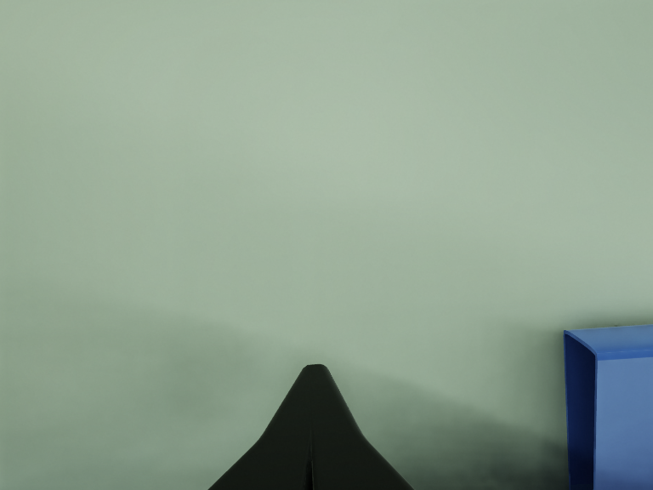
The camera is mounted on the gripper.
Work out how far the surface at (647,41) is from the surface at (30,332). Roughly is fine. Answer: Close to 16cm.
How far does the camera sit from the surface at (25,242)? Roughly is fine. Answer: The camera is 13cm from the surface at (25,242).
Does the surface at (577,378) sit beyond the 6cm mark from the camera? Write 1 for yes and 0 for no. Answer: 1
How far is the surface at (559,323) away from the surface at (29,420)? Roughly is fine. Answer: roughly 13cm
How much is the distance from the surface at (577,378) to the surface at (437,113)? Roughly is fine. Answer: Looks like 7cm.
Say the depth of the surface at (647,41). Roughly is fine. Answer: The camera is 13cm from the surface at (647,41).
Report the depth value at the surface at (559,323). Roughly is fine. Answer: I'd estimate 13cm.
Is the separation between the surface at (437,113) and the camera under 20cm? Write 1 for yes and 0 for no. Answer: 1
